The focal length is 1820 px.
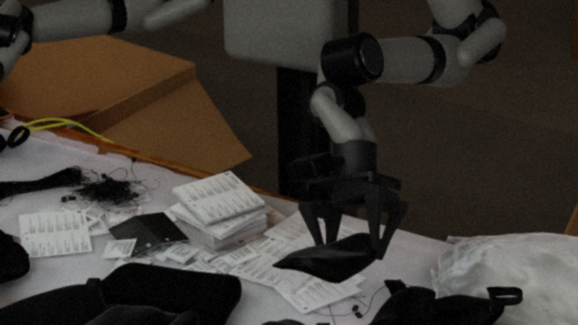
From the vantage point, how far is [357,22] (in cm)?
277.9

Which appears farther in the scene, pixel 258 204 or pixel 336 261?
pixel 258 204

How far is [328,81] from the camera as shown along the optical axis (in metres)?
2.254

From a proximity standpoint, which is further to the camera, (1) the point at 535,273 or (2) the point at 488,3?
(2) the point at 488,3

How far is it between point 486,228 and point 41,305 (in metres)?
1.867

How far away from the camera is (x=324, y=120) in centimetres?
223.0

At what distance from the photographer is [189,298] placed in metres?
2.270

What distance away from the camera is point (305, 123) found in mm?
2780

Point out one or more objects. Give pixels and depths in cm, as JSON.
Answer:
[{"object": "large white card", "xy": [67, 229], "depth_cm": 246.7}, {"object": "black pouch", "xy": [338, 270], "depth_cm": 208.7}, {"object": "black folded card", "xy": [143, 225], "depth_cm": 246.7}]

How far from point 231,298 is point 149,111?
0.982m

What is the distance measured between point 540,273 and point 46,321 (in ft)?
2.014

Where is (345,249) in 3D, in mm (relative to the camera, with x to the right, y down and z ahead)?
(68, 105, 2187)

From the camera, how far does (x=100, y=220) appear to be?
2496 mm

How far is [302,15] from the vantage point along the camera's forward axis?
8.380ft

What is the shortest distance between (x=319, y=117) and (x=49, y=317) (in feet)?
1.362

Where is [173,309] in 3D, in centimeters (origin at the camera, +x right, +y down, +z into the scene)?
(-14.4, 18.3, 226.7)

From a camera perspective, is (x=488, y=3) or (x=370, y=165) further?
(x=488, y=3)

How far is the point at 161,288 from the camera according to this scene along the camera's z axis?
228.9cm
